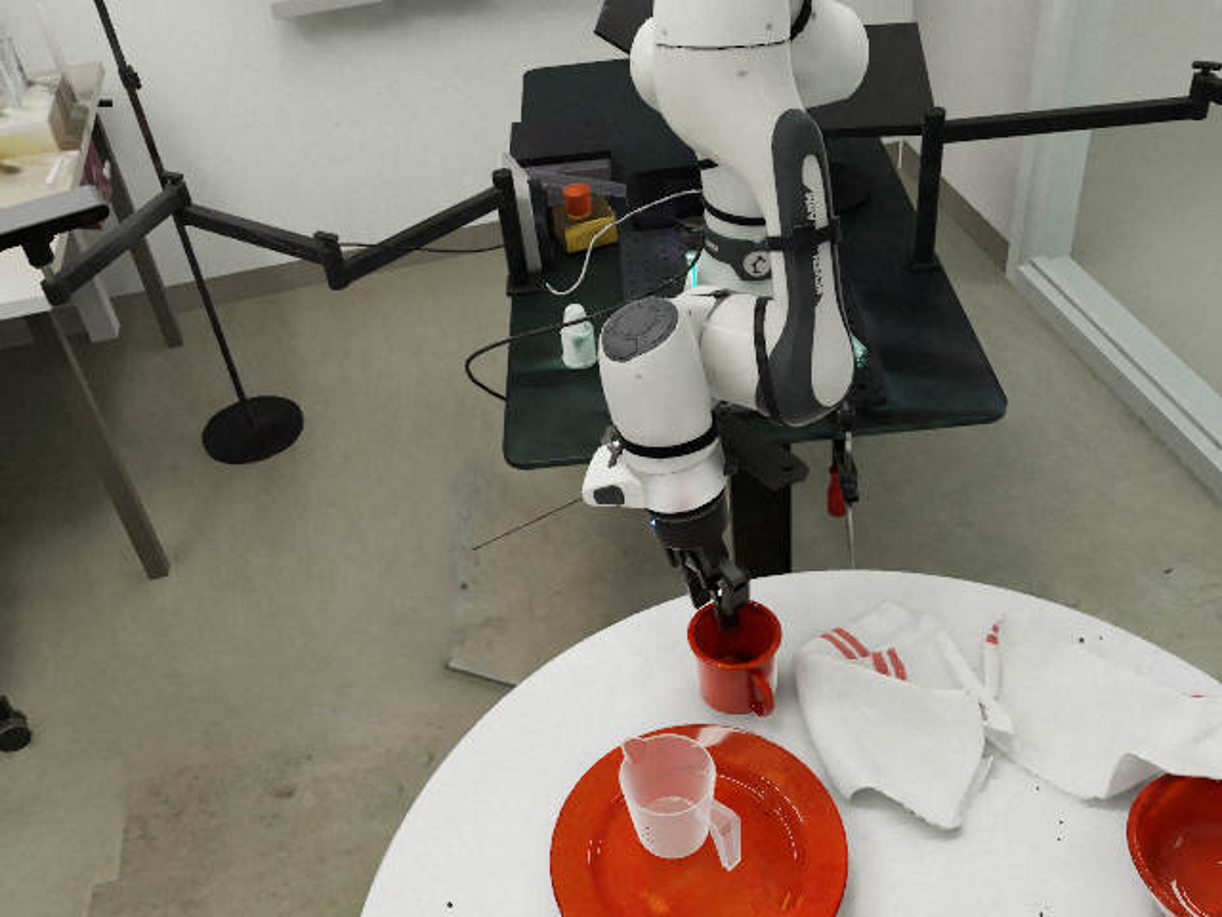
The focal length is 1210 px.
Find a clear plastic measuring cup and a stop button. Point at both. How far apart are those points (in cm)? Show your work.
Clear plastic measuring cup: at (684, 788), depth ≈ 110.2 cm
Stop button: at (577, 235), depth ≈ 177.0 cm
Difference across the image ≈ 63.5 cm
Depth difference = 177.0 - 110.2 = 66.8 cm
Straight-line distance = sqrt(difference across the image^2 + depth difference^2) = sqrt(63.5^2 + 66.8^2) = 92.2 cm
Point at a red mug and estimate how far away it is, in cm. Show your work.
Pixel: (734, 686)
Edges: (693, 652), (776, 661)
Size in pixels = sqrt((776 - 693)^2 + (661 - 652)^2) = 83 px
Physical size ≈ 8.2 cm
Distance from the camera = focal length * physical size / size in pixels = 1210 * 8.2 / 83 = 119.5 cm
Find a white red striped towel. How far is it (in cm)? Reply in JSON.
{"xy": [1102, 719], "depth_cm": 113.2}
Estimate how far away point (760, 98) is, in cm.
94.9
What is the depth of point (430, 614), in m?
2.358
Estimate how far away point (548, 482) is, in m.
2.627
